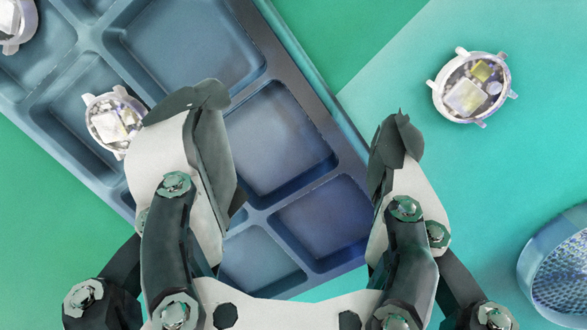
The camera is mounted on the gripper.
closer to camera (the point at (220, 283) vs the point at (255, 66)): The point at (220, 283)
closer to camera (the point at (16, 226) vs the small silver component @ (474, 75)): The small silver component @ (474, 75)
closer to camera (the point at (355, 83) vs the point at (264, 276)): The point at (355, 83)
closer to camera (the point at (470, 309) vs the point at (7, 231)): The point at (470, 309)
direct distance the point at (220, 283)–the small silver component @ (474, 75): 160 millimeters
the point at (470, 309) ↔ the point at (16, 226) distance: 304 millimeters
